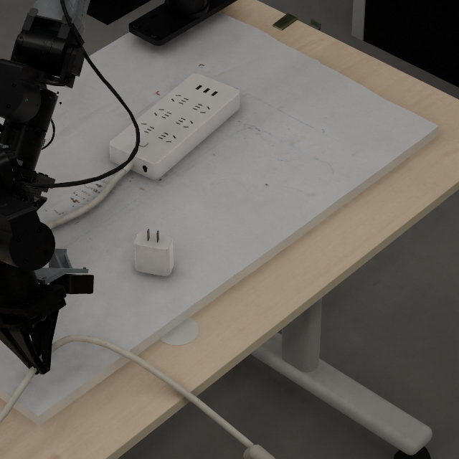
### narrower than 0.024 meters, the white usb charger plug? Answer yes or no.
No

### If I drew a straight line from the white power strip at x=161, y=130 to the white power strip cord at x=257, y=450, how long would it be, in meters? Answer in a sentence.
They're about 0.55 meters apart.

### Which one is closer to the lens, the white power strip at x=161, y=130 or the white power strip cord at x=257, y=450, in this image? Answer in a sentence.
I'd say the white power strip cord.

